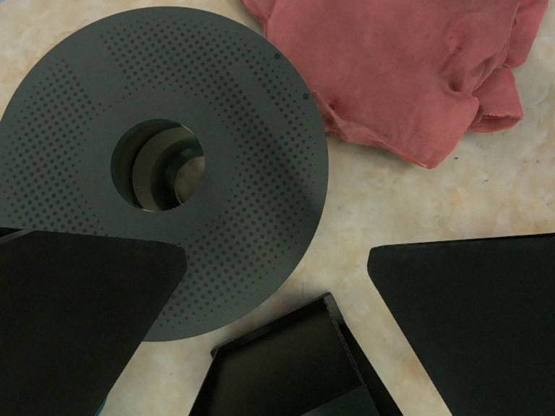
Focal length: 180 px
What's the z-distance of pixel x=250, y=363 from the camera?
approximately 13.2 cm
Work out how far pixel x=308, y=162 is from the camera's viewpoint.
approximately 10.3 cm
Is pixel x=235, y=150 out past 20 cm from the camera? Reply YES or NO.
NO
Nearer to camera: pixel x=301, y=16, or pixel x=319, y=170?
pixel x=319, y=170
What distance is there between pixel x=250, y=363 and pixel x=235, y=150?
approximately 15.1 cm
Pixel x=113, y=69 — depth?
approximately 10.8 cm
